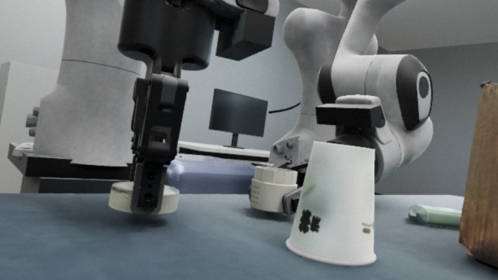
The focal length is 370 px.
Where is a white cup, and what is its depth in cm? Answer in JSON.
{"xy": [339, 170], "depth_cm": 28.1}
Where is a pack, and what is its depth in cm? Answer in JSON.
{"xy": [423, 215], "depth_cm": 49.0}
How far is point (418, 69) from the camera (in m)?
0.530
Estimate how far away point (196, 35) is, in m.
0.296
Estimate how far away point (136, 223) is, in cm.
30.8
